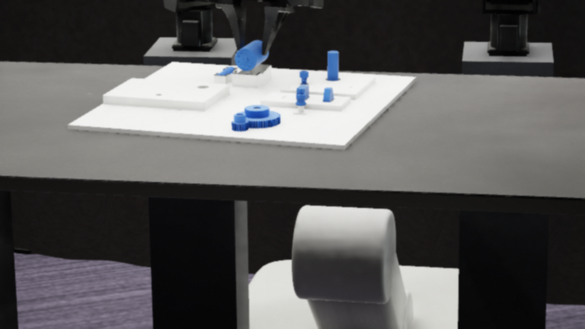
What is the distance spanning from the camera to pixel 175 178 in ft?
7.073

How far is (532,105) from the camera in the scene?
247.5 centimetres

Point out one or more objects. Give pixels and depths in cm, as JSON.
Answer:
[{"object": "white task board", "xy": [199, 110], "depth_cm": 243.7}, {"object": "large blue round gear", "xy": [254, 115], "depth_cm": 235.8}, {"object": "thick blue cylinder", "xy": [249, 59], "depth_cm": 255.6}, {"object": "blue peg", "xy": [331, 72], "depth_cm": 256.0}]

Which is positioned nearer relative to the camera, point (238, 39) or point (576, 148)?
point (576, 148)

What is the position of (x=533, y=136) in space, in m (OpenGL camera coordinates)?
(0.314, 0.036, -2.319)

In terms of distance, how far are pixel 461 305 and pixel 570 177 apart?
2.463 ft

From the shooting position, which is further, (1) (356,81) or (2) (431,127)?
(1) (356,81)

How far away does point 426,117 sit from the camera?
241.8 centimetres

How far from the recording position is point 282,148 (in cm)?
228.0

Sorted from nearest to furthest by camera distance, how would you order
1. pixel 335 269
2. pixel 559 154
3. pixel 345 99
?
pixel 559 154 → pixel 345 99 → pixel 335 269

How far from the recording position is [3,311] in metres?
2.517

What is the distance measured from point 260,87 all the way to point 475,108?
0.317 meters

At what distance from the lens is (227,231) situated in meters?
2.872

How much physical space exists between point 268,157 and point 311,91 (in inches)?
11.31

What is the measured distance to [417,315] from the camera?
10.296ft

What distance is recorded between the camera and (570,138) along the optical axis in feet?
7.580

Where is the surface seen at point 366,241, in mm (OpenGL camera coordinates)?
(112, -117, -2724)

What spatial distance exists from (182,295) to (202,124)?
23.87 inches
